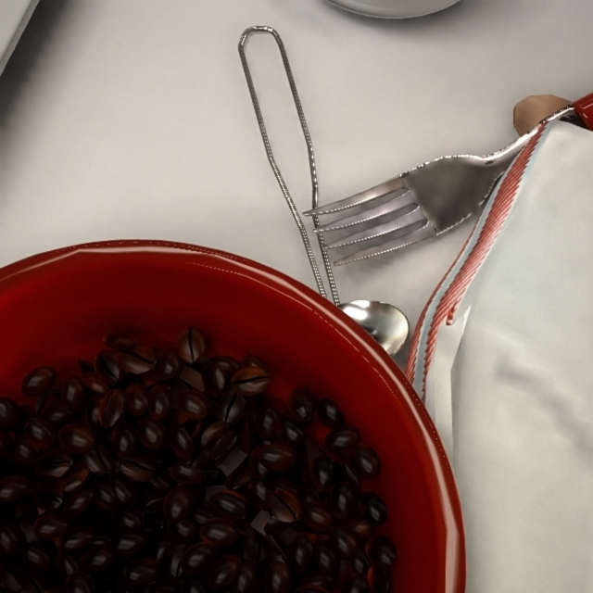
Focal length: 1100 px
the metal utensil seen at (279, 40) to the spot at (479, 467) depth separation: 0.069m
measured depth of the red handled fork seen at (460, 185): 0.362m
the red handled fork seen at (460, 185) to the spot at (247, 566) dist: 0.143m
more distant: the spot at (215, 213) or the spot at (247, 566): The spot at (215, 213)
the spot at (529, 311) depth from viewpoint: 0.323m
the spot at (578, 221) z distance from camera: 0.333m
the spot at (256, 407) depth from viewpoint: 0.320m
